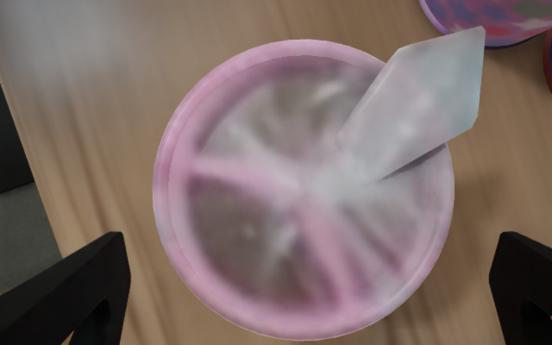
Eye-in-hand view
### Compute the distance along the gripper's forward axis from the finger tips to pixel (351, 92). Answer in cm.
Around 1.0 cm

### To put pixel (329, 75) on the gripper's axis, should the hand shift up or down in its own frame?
Up

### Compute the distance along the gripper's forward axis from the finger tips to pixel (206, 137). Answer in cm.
Around 0.6 cm

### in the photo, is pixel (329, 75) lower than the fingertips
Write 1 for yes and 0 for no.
0

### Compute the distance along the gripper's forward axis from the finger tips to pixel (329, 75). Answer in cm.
Around 1.2 cm

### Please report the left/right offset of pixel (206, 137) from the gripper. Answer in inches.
0.9 in to the left

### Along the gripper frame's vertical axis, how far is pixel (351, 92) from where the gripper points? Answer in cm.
3.4 cm up

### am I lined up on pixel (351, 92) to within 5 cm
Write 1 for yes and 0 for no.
1

